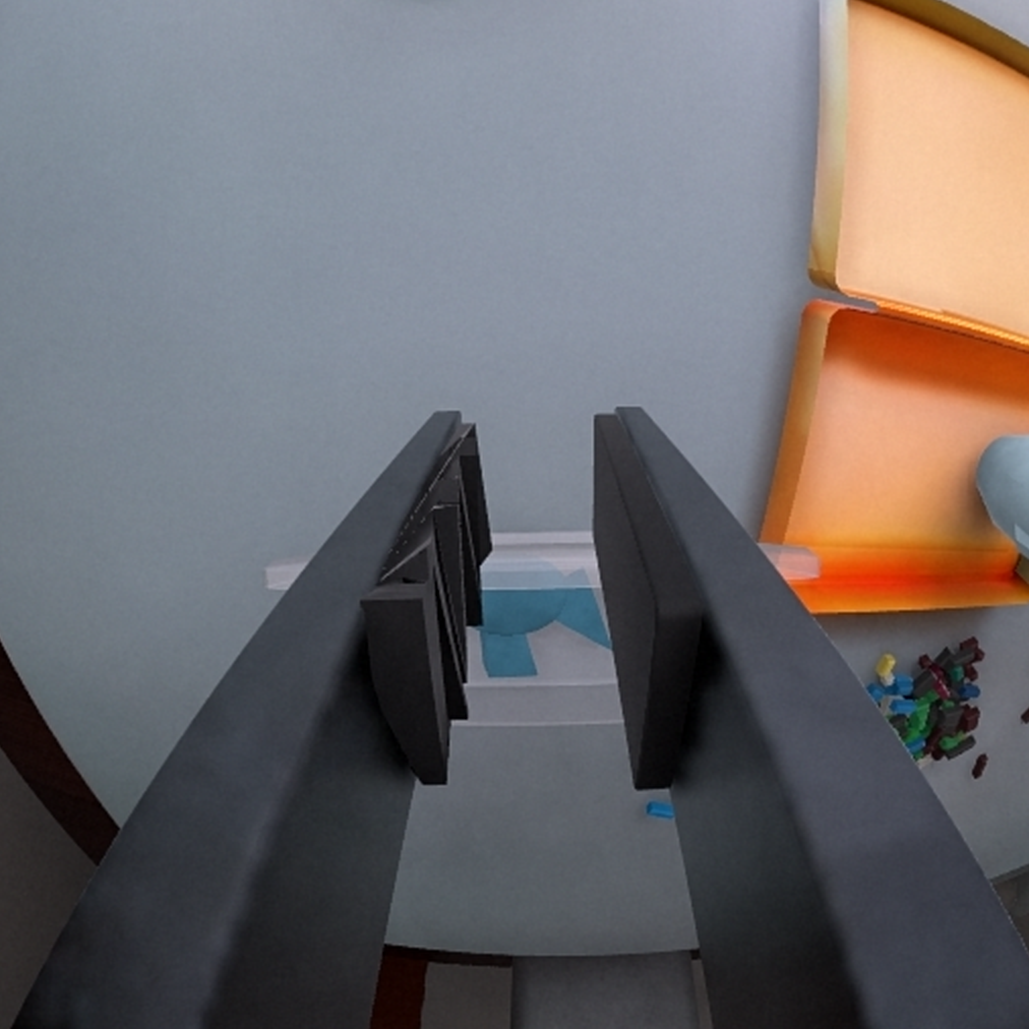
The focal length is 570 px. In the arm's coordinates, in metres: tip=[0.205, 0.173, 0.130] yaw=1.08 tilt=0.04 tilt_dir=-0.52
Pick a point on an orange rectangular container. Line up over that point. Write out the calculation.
Orange rectangular container: pixel (962, 228)
Spot straight below the gripper: (539, 364)
Offset right in the picture ≈ 0.128 m
Offset up in the picture ≈ 0.049 m
Picture right, in the arm's axes = (cos(yaw), sin(yaw)) = (cos(1.08), sin(1.08)) = (0.471, 0.882)
Picture up, in the arm's axes = (-sin(yaw), cos(yaw)) = (-0.882, 0.471)
Move = offset right · picture right + offset up · picture up = 0.128 · (0.471, 0.882) + 0.049 · (-0.882, 0.471) = (0.017, 0.136) m
Goal = tip + move = (0.205, 0.173) + (0.017, 0.136) = (0.222, 0.309) m
Distance to move = √(0.017² + 0.136²) = 0.137 m
Lined up to begin with (within 0.02 m)? 0.137 ≥ 0.02, so no
